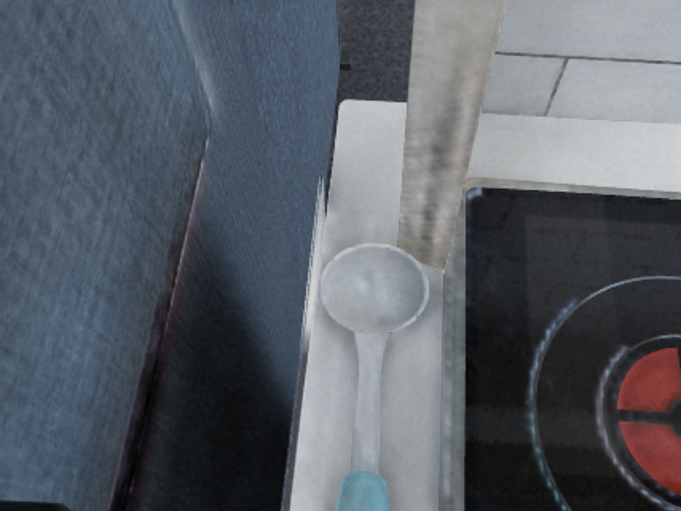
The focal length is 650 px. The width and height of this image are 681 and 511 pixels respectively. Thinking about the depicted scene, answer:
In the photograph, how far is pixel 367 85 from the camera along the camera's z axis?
110.4 cm

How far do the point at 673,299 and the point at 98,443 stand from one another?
8.78 inches

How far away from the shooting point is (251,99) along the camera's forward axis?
466mm

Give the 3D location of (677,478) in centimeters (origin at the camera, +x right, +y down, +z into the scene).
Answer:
(11.0, 7.3, 20.7)

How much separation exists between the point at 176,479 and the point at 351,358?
168 mm

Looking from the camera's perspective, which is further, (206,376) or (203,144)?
(206,376)

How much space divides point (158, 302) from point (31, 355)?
0.107 meters

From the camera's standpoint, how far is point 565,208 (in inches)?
9.96

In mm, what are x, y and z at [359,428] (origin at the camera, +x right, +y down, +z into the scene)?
(7, 59, 219)

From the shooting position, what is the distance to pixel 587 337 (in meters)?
0.230

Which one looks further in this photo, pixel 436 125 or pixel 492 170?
pixel 492 170

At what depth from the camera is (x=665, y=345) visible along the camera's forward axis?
0.227 meters

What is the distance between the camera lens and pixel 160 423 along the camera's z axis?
31.8 centimetres

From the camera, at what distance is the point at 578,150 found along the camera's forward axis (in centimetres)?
27.0

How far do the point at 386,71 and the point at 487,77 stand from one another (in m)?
1.009

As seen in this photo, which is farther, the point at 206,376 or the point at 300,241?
the point at 300,241

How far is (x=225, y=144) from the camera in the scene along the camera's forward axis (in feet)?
1.329
